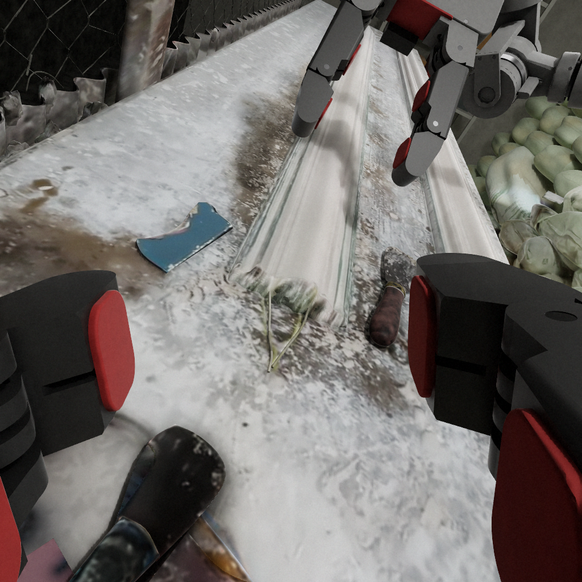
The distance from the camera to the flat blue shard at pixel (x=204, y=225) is 44.5 centimeters.
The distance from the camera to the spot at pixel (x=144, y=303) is 34.3 centimeters.
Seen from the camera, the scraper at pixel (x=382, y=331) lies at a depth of 41.1 centimeters.
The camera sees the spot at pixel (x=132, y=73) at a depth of 66.6 centimeters.
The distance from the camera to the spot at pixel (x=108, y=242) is 37.7 centimeters.
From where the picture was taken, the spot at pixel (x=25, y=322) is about 10.7 centimeters away.
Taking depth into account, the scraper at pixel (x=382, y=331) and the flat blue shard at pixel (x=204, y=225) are 21.1 centimeters apart.
